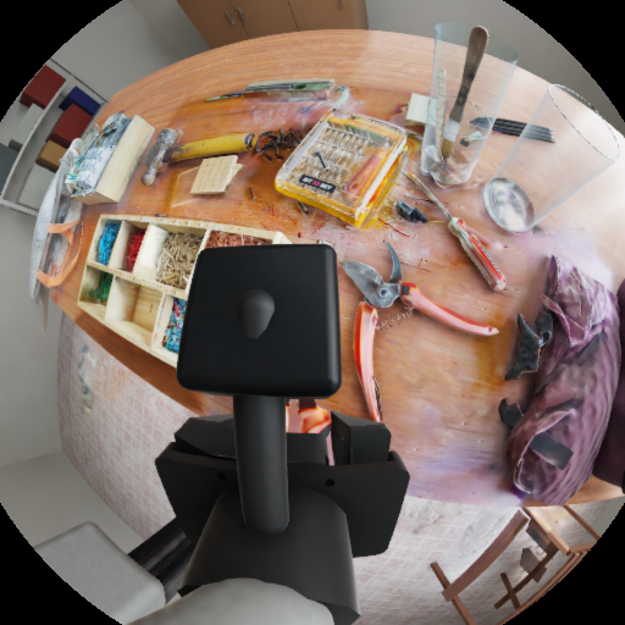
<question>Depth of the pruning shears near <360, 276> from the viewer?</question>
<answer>Approximately 21.9 centimeters.</answer>
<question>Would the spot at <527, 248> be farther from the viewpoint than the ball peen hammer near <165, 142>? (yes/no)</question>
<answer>no</answer>
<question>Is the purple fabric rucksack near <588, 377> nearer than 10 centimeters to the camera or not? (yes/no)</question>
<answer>no</answer>
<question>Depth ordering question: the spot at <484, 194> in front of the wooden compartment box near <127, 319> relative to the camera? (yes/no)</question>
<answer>yes</answer>
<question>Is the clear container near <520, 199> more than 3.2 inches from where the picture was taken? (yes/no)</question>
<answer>yes</answer>
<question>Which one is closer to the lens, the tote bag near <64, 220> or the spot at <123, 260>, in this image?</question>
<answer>It looks like the spot at <123, 260> is nearer.</answer>
